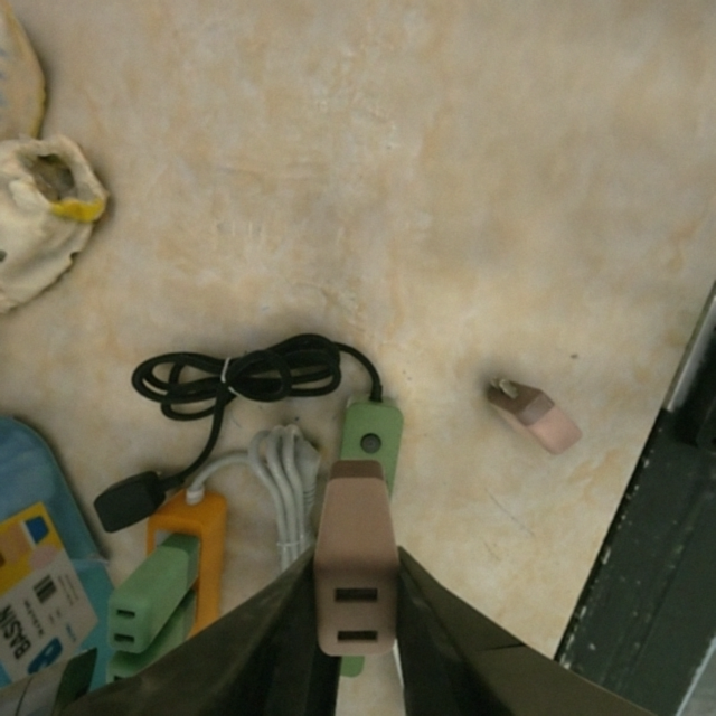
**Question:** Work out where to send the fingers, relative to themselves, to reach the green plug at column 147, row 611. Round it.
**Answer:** left 13cm, down 10cm and forward 3cm

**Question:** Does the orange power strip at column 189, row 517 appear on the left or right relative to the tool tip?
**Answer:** left

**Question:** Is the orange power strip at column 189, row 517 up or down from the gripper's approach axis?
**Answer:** down

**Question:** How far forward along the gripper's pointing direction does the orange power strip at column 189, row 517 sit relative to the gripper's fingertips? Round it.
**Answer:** ~8cm

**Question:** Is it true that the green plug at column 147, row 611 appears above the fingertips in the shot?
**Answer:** no

